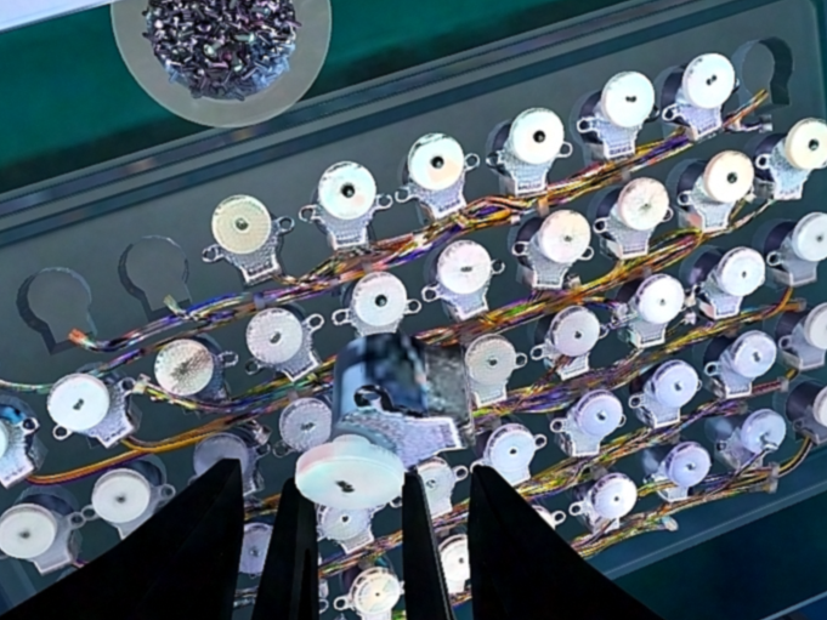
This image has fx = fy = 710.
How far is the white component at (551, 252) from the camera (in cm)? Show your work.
Actual size ≈ 3.0 cm
Edges: (519, 261), (588, 243)
Size in pixels = √((588 - 519)² + (261 - 243)²) = 71 px
Depth = focal length · actual size / size in pixels = 710 · 3.0 / 71 = 30.0 cm
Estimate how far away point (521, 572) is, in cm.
7.7
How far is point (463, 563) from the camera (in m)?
0.319
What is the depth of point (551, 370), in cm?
31.9
